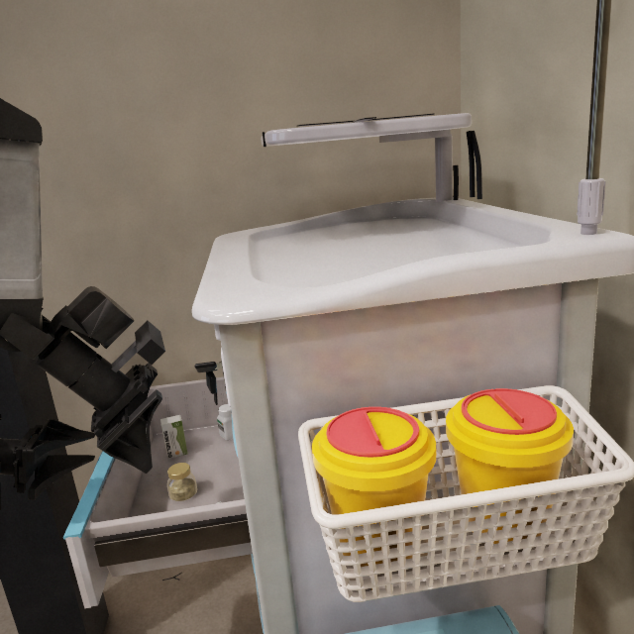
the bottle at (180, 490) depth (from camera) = 35 inches
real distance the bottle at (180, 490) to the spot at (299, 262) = 17 inches
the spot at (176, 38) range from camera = 47 inches
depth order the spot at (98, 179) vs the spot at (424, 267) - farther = the spot at (98, 179)
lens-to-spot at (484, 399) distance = 23 inches
